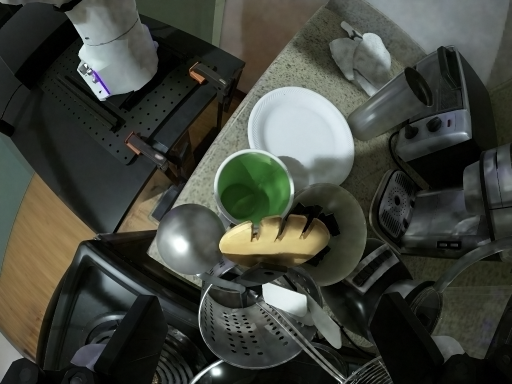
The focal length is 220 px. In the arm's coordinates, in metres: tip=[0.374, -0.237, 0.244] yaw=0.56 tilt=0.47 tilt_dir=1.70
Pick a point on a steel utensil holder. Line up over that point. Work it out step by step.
Steel utensil holder: pixel (273, 343)
Where the gripper would land: (224, 243)
Error right in the picture ≈ 0.045 m
Error up in the picture ≈ -0.111 m
Picture right, in the arm's axes = (cos(yaw), sin(yaw)) = (cos(0.56), sin(0.56)) = (0.847, 0.531)
Picture up, in the arm's axes = (-sin(yaw), cos(yaw)) = (-0.531, 0.847)
Move = error right × picture right + error up × picture up = 0.045 × (0.847, 0.531) + (-0.111) × (-0.531, 0.847) = (0.097, -0.070) m
New position = tip + move = (0.374, -0.237) + (0.097, -0.070) = (0.471, -0.307) m
Length of the move = √(0.097² + (-0.070)²) = 0.120 m
Lined up before the move (within 0.02 m)? 0.120 ≥ 0.02, so no
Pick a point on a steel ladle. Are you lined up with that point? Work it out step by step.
Steel ladle: pixel (187, 230)
Where the gripper would land: (224, 243)
Error right in the picture ≈ -0.040 m
Error up in the picture ≈ 0.026 m
Picture right, in the arm's axes = (cos(yaw), sin(yaw)) = (cos(0.56), sin(0.56)) = (0.847, 0.531)
Picture up, in the arm's axes = (-sin(yaw), cos(yaw)) = (-0.531, 0.847)
Move = error right × picture right + error up × picture up = -0.040 × (0.847, 0.531) + 0.026 × (-0.531, 0.847) = (-0.048, 0.001) m
New position = tip + move = (0.374, -0.237) + (-0.048, 0.001) = (0.326, -0.236) m
Length of the move = √((-0.048)² + 0.001²) = 0.048 m
Lined up (within 0.02 m)? 0.048 ≥ 0.02, so no
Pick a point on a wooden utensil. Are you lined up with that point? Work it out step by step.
Wooden utensil: pixel (301, 249)
Where the gripper would land: (224, 243)
Error right in the picture ≈ 0.030 m
Error up in the picture ≈ 0.016 m, ignoring height (the point only appears below the landing spot because of the viewpoint)
Picture right, in the arm's axes = (cos(yaw), sin(yaw)) = (cos(0.56), sin(0.56)) = (0.847, 0.531)
Picture up, in the arm's axes = (-sin(yaw), cos(yaw)) = (-0.531, 0.847)
Move = error right × picture right + error up × picture up = 0.030 × (0.847, 0.531) + 0.016 × (-0.531, 0.847) = (0.017, 0.029) m
New position = tip + move = (0.374, -0.237) + (0.017, 0.029) = (0.391, -0.208) m
Length of the move = √(0.017² + 0.029²) = 0.034 m
Lined up (within 0.02 m)? 0.034 ≥ 0.02, so no
